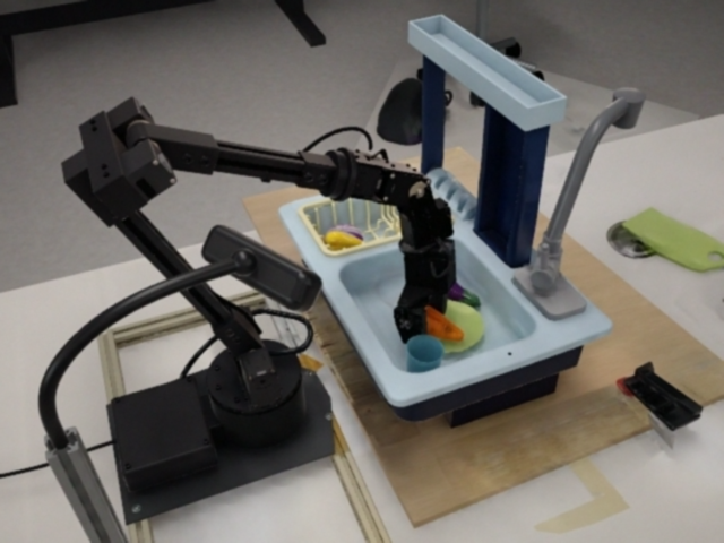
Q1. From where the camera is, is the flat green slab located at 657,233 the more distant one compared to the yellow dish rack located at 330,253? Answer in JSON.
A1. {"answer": true}

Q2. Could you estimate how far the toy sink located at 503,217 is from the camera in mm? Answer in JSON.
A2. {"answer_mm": 844}

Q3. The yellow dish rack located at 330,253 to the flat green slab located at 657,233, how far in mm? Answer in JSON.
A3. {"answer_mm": 518}

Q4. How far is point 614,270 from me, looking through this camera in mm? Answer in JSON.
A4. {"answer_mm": 1030}

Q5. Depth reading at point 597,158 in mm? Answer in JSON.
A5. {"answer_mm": 1237}

